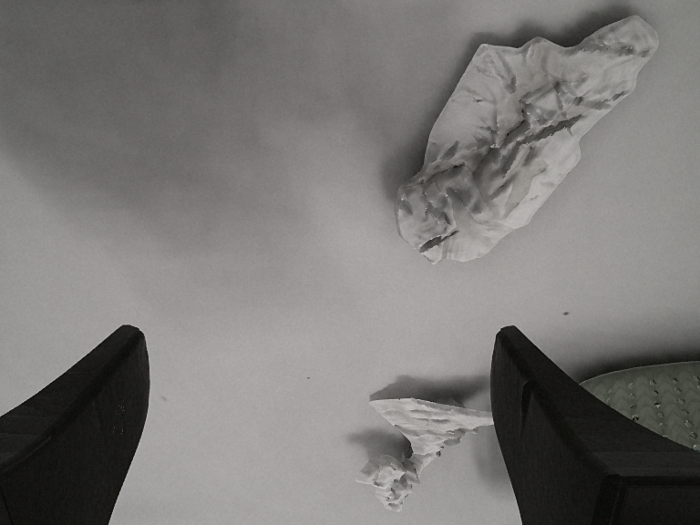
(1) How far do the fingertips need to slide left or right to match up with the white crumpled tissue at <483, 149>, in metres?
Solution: right: 0.051 metres
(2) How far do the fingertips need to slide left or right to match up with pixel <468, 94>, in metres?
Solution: right: 0.043 metres
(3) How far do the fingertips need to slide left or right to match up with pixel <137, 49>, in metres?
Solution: left: 0.054 metres
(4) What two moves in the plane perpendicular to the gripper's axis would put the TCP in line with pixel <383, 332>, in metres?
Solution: right: 0.023 metres, down: 0.051 metres
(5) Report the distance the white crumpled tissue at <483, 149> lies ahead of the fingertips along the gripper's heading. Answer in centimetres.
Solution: about 5.8 centimetres
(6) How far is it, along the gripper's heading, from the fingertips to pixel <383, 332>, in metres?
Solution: about 0.099 metres
